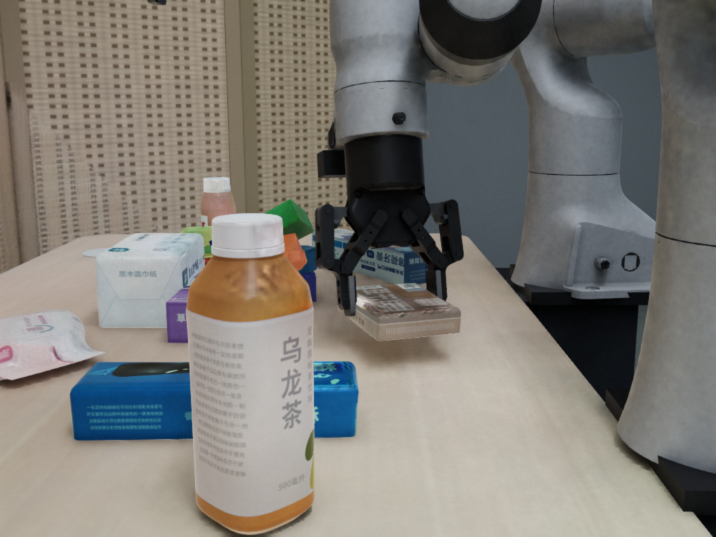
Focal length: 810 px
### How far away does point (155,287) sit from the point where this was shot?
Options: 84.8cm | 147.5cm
84.8cm

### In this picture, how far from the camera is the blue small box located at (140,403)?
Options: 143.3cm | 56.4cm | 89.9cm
56.4cm

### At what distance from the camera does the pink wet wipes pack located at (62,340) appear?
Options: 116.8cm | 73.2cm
73.2cm

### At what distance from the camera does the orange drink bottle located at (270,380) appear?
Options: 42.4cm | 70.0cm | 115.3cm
42.4cm

